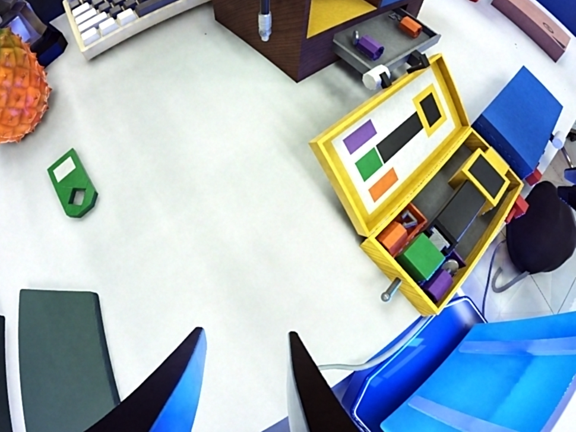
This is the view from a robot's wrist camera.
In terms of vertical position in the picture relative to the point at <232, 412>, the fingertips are further up.
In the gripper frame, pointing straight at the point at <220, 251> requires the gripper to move down.
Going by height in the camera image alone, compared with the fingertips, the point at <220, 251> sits higher.
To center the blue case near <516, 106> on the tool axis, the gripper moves 26 centimeters to the right and 8 centimeters up.
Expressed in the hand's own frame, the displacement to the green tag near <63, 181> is 18 centimeters to the left, 1 centimeter up and 15 centimeters forward.
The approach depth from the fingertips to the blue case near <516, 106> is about 20 centimeters.
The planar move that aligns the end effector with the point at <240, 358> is 1 centimeter to the left and 9 centimeters down.
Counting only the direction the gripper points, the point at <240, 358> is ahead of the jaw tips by 7 centimeters.
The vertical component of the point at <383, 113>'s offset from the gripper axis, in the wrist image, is 6 centimeters up.
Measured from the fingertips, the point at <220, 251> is 13 centimeters away.
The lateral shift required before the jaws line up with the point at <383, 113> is 9 centimeters to the right.
